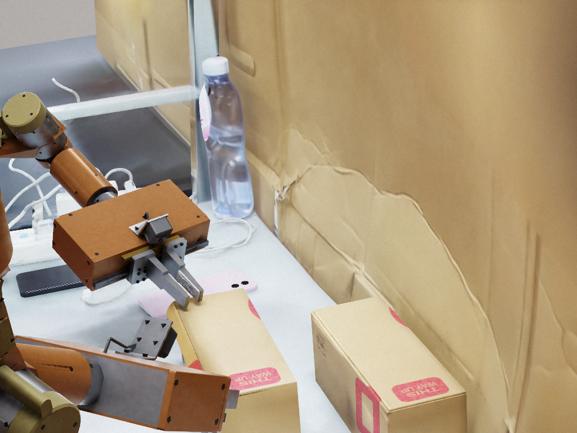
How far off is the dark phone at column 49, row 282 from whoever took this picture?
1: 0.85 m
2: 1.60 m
2

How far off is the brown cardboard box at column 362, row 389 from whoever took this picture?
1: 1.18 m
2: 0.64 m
1

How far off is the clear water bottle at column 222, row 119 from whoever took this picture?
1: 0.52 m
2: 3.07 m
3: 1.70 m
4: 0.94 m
3

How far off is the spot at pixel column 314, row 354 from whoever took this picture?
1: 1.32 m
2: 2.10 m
1

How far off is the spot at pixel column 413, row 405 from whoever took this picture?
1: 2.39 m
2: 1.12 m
2

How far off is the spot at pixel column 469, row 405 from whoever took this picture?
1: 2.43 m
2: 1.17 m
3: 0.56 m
2

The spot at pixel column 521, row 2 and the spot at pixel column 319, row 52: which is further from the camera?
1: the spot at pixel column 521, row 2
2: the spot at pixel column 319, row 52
2

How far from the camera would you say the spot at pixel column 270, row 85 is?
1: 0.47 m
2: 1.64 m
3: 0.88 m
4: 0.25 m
2

